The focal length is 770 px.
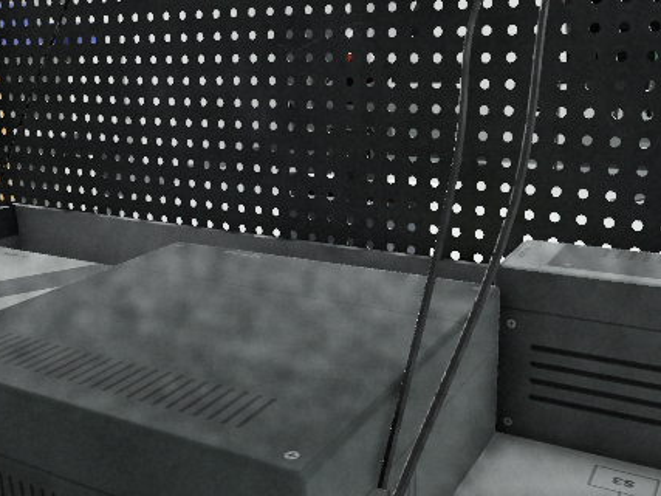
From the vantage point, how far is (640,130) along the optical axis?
44.0 cm

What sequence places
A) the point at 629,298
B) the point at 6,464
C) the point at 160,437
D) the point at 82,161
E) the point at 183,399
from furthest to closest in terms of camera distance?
the point at 82,161, the point at 629,298, the point at 6,464, the point at 183,399, the point at 160,437

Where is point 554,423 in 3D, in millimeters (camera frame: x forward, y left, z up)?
(386, -112, -88)

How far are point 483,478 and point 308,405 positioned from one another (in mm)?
140

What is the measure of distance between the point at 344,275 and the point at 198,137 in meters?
0.25

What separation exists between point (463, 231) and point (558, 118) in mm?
94

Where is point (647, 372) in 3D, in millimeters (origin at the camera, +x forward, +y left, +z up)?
(356, -146, -58)

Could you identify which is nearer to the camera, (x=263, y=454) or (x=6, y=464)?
(x=263, y=454)

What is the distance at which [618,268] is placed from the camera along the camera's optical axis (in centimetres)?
36.9

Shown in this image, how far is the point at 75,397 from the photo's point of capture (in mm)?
275

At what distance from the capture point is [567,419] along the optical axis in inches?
15.04

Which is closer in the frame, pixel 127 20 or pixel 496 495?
pixel 496 495

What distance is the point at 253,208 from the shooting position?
592 mm

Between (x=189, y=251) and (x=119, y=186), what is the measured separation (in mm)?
235

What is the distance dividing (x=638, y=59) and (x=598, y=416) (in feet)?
0.66

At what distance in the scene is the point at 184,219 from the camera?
2.065 feet

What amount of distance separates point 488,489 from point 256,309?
0.446 ft

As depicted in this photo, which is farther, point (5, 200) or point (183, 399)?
point (5, 200)

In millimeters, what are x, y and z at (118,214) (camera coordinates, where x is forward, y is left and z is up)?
(667, 184, 29)

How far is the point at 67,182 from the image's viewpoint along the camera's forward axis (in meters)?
0.69

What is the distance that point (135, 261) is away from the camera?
436mm

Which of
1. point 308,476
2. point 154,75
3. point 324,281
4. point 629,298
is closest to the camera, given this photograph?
point 308,476

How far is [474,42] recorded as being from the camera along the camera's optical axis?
1.570 feet
